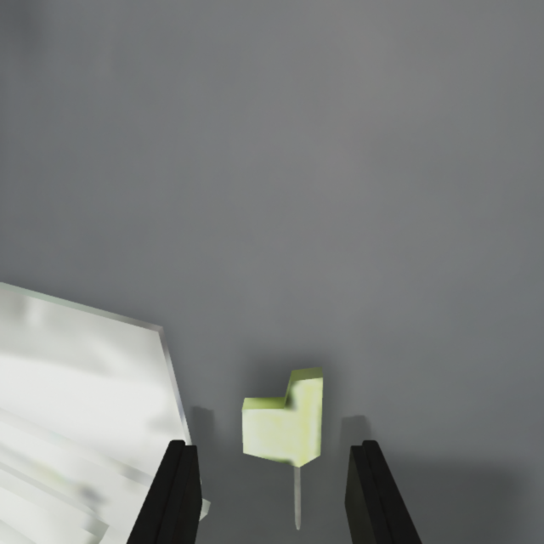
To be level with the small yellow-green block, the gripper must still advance 1 centimeter.
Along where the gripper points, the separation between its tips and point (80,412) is 2 centimeters.
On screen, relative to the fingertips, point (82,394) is higher.
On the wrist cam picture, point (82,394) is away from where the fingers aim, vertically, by 1 centimeter up.
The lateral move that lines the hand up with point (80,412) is 6 centimeters left.
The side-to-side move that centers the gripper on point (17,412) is 9 centimeters left.
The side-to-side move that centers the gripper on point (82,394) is 6 centimeters left.
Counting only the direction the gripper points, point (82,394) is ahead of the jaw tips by 2 centimeters.
